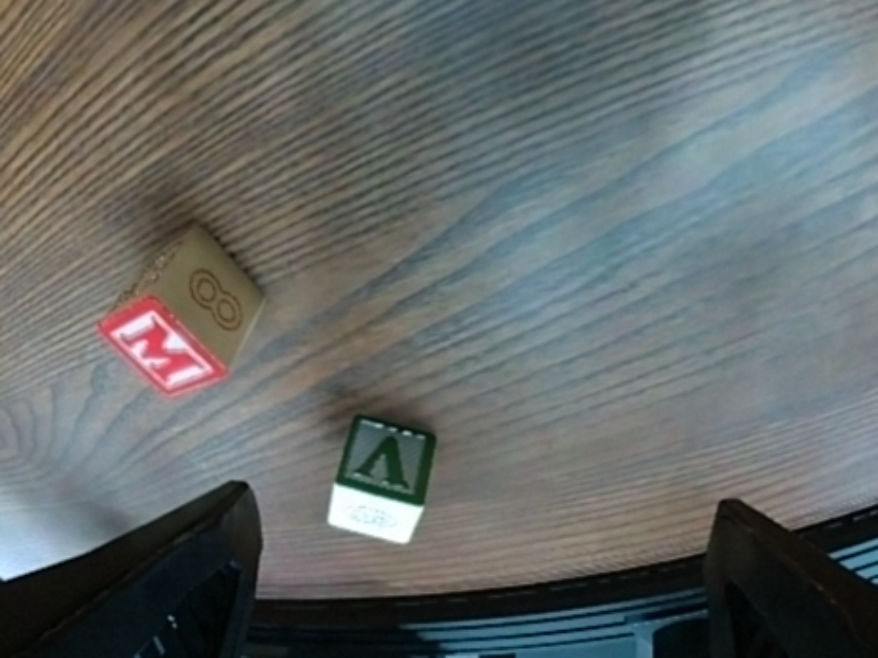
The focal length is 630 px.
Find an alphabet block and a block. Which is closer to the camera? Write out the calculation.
Alphabet block: pixel (181, 294), depth ≈ 14.6 cm
Block: pixel (391, 492), depth ≈ 18.4 cm
Depths: 14.6 < 18.4
Closer to the camera: alphabet block
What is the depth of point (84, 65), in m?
0.134
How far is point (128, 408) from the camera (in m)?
0.227
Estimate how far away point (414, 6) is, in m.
0.120
